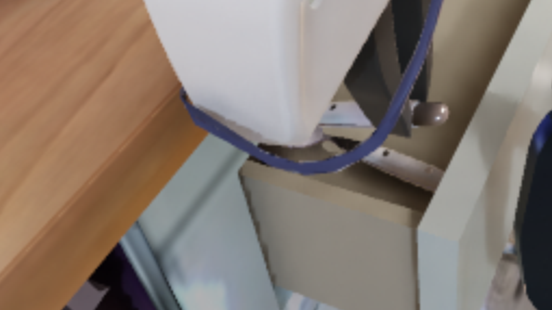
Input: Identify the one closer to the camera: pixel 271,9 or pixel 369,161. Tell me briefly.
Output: Should be pixel 271,9.
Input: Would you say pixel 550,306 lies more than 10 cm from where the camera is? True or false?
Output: True
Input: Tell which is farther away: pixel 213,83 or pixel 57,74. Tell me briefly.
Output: pixel 57,74
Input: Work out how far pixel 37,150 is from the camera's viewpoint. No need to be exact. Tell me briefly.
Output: Close to 22 cm.
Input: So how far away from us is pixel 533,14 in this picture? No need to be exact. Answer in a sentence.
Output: It's about 37 cm away.
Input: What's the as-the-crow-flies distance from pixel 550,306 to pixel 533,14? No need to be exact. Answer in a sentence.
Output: That's roughly 17 cm.
